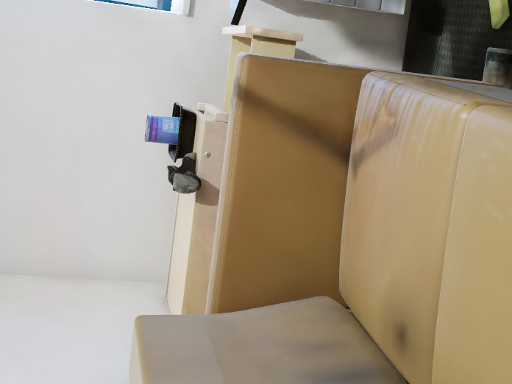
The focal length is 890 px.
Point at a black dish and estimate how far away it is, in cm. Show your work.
Position in the image: (188, 121)
Endpoints: (179, 158), (185, 107)
Size in the image = √((185 − 179)² + (158 − 107)²) = 51 px
True size ≈ 13.3 cm
Depth = focal length × true size ÷ size in the image = 890 × 13.3 ÷ 51 = 232.1 cm
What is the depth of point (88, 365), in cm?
196.7
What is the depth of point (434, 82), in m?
1.81
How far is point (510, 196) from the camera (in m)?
1.20
